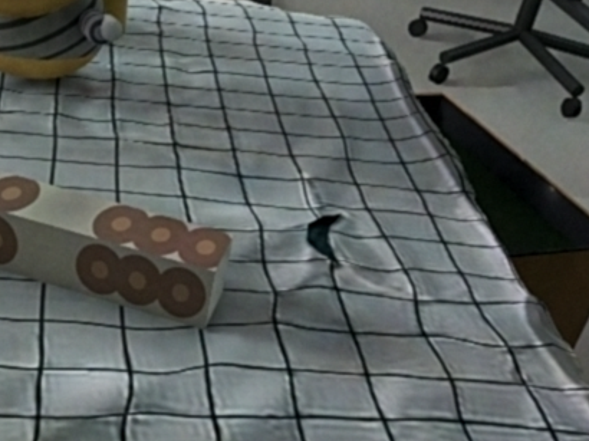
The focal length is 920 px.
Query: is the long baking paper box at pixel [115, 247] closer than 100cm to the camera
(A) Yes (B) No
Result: (A)
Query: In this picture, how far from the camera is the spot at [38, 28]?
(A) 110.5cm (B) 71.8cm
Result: (B)
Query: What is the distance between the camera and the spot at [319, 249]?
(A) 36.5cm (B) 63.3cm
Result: (B)
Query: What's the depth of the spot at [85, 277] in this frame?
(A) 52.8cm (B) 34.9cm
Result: (A)
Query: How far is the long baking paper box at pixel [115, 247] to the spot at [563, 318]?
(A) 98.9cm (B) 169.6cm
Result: (A)
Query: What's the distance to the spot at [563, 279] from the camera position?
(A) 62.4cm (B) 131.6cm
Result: (B)
